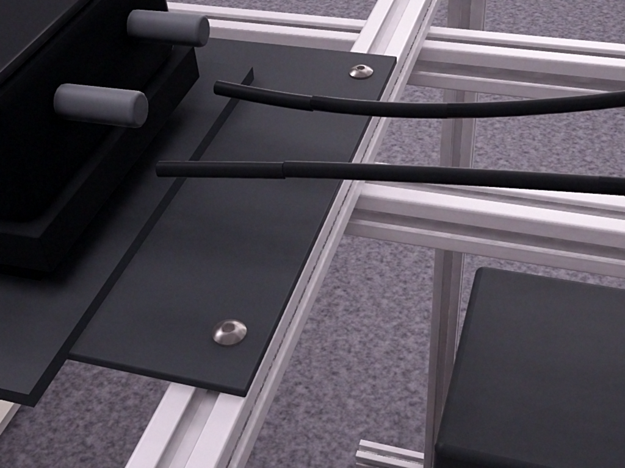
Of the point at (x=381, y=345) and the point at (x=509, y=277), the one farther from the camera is the point at (x=381, y=345).
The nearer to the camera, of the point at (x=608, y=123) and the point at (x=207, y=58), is the point at (x=207, y=58).
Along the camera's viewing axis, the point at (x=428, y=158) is 128.4 cm out.
